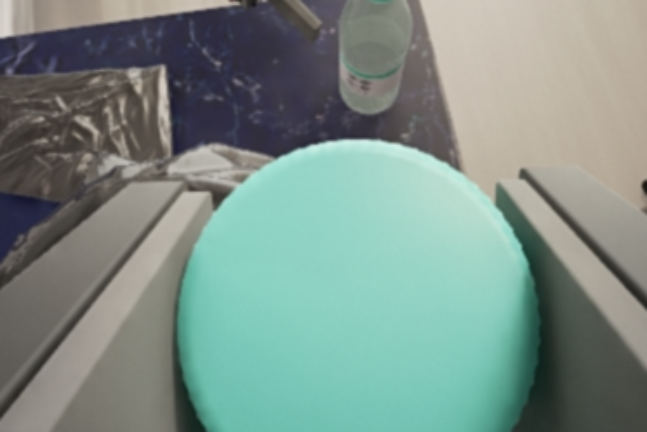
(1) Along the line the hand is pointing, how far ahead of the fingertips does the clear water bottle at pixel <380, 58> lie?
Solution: 410 mm
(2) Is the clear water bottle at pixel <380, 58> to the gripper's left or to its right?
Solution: right
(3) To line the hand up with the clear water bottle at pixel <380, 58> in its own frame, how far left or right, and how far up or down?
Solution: 28 mm right, 23 mm down
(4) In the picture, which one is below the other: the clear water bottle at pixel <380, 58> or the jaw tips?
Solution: the jaw tips
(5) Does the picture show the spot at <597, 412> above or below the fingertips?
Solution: below
